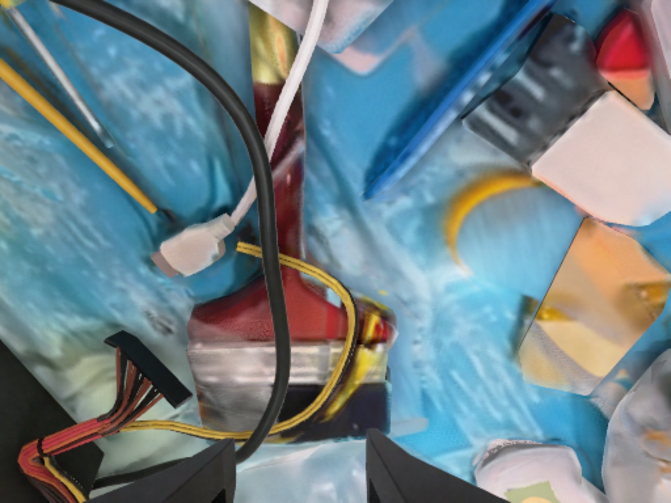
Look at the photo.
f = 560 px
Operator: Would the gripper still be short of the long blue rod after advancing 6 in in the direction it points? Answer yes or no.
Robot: No
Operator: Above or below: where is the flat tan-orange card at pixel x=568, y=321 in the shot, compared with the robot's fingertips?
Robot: Above
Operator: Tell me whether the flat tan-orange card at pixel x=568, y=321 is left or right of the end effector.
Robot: right
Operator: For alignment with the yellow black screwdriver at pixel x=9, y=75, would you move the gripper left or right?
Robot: left
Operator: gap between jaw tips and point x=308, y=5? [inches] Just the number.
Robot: 5.6
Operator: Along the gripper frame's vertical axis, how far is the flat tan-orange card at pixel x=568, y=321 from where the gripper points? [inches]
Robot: down: 0.5
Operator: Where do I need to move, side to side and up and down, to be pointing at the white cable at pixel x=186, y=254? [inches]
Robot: left: 2.2, up: 1.2
